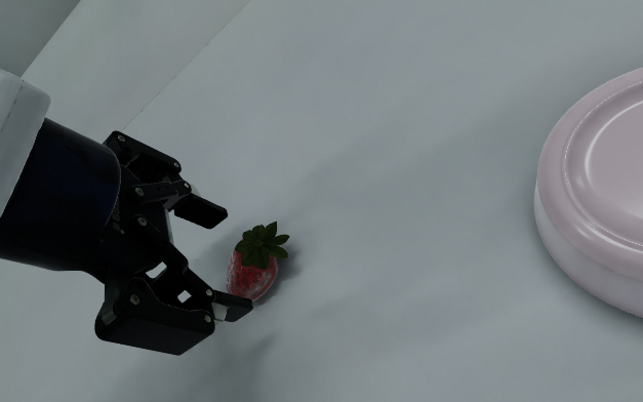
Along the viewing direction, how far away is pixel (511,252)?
~10.3 inches

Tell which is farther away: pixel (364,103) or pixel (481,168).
pixel (364,103)

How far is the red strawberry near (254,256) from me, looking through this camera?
~12.8 inches

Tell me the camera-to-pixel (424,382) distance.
~10.3 inches

